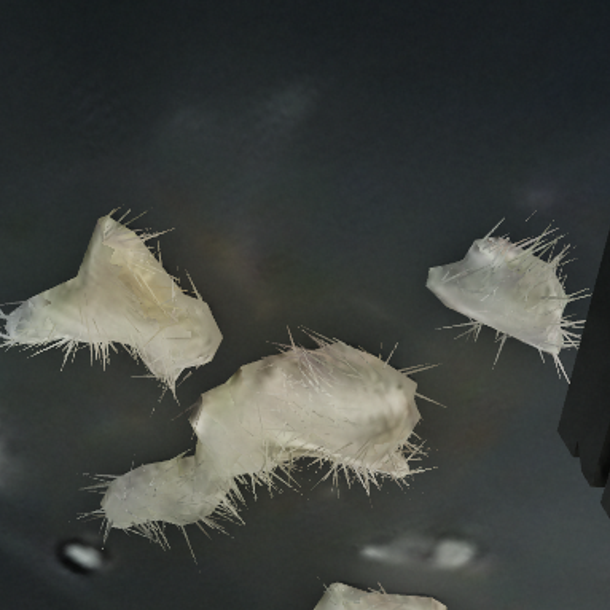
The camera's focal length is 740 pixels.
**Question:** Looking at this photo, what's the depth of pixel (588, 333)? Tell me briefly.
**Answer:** It's roughly 72 millimetres from the lens.

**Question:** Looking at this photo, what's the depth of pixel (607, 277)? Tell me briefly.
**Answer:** It's about 68 millimetres away.

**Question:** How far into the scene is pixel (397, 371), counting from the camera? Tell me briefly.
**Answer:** The camera is 129 millimetres from pixel (397, 371).

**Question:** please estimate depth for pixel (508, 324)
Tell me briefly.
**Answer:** About 119 millimetres.

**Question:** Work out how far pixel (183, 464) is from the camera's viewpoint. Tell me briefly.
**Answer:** Estimated at 134 millimetres.

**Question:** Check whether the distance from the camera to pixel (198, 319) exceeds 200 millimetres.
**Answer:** no

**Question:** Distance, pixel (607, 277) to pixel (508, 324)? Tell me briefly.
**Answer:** Approximately 52 millimetres.

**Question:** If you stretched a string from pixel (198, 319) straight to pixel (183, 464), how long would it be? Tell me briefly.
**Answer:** Somewhere around 32 millimetres.

